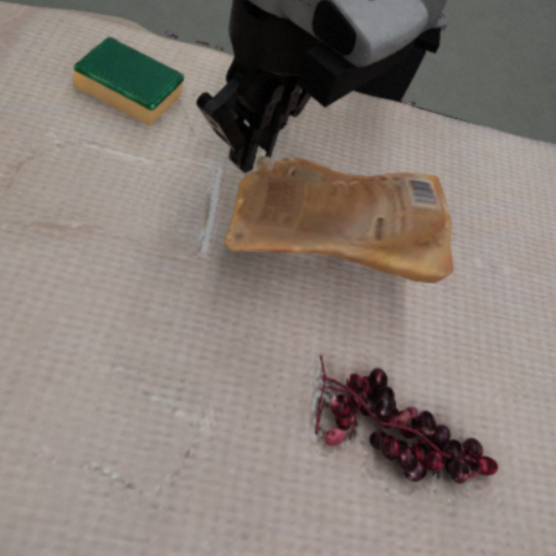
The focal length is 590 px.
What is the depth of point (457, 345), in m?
0.59
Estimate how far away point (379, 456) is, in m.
0.51
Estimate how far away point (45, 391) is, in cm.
46.8
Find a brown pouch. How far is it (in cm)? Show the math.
Position in the image: (407, 241)
Edge pixels: (237, 197), (451, 232)
Apparent span = sqrt((451 - 237)^2 + (232 - 197)^2) = 217 px
Actual span ≈ 18.6 cm
Distance from the camera = focal length * actual span / apparent span = 590 * 18.6 / 217 = 50.6 cm
